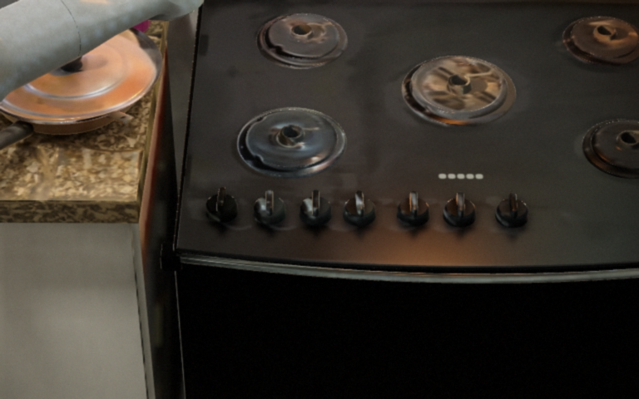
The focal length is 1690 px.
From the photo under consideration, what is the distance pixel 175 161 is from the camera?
118.37 inches

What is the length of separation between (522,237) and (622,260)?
0.138 metres

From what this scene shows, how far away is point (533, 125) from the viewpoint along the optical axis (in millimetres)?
2473

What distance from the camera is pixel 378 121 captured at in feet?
8.134

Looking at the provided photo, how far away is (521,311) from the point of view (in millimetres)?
2353

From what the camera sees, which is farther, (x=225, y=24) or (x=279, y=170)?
(x=225, y=24)

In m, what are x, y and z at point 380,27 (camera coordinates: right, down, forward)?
(0.096, -0.272, 2.655)

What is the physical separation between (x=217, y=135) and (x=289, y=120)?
10.7cm

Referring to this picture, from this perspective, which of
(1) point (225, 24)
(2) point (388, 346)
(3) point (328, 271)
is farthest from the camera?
(1) point (225, 24)

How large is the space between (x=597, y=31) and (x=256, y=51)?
20.91 inches

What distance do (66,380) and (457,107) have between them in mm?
743

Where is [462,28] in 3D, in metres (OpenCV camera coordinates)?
(0.224, -0.269, 2.652)

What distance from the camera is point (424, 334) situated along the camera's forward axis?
238.6cm

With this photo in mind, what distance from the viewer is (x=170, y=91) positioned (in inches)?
114.31

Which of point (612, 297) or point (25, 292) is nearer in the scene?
point (612, 297)

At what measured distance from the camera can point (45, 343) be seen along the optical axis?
2.578 m

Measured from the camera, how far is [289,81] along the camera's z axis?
2.552 m
